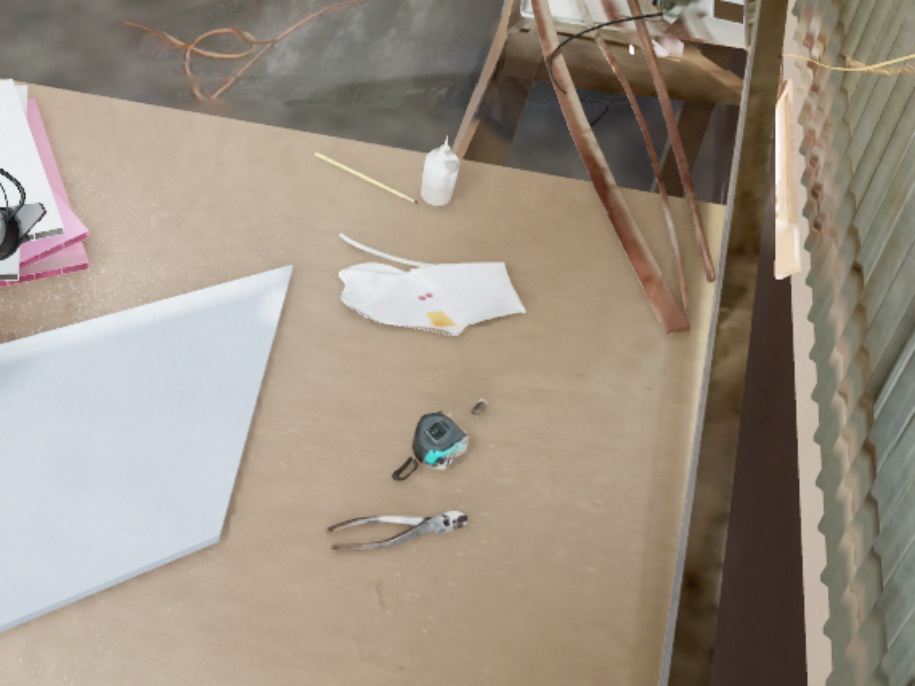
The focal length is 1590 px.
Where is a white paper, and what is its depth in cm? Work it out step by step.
Position in the image: (434, 298)
Endpoints: (343, 300), (520, 298)
Apparent size = sqrt((520 - 343)**2 + (300 - 298)**2) = 177 px
Physical size ~ 27.4 cm
Distance from the camera = focal length * physical size / apparent size = 1590 * 27.4 / 177 = 246.1 cm
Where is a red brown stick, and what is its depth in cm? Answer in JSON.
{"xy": [681, 161], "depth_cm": 270.0}
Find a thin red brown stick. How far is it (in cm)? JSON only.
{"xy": [630, 93], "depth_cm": 280.0}
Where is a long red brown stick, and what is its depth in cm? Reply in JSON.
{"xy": [583, 142], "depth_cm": 271.0}
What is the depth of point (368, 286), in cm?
243.6
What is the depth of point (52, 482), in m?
2.114
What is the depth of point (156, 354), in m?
2.288
